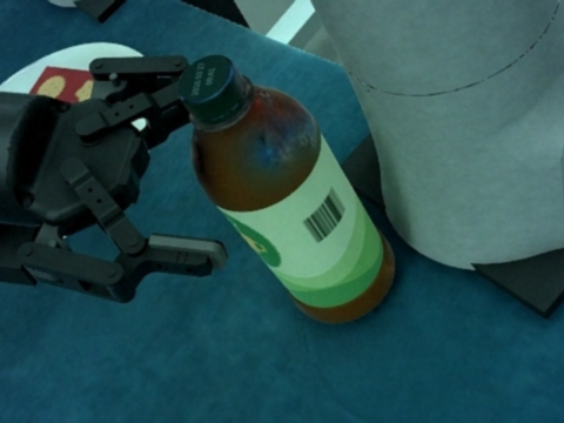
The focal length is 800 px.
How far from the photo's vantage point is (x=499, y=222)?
0.426 m

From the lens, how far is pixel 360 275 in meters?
0.449

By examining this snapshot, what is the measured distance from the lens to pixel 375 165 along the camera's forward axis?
0.519 meters

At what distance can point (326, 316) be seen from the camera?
1.547 ft

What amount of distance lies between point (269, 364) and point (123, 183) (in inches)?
5.68

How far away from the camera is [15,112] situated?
0.428m

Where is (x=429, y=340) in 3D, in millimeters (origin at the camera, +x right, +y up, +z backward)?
(84, -73, -454)

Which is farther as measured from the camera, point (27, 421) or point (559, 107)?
point (27, 421)

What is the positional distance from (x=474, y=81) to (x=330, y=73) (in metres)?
0.257

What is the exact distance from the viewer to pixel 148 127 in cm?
47.1

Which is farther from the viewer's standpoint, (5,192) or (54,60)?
(54,60)

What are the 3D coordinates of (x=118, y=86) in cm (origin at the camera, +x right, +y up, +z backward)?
(-9.6, 7.4, -47.2)

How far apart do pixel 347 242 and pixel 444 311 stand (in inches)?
3.14

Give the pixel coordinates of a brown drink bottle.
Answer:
(344,272)

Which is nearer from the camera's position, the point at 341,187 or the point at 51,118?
the point at 341,187

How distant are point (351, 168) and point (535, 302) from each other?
0.504 ft

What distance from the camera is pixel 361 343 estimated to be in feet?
1.540

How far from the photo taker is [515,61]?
34.8 centimetres
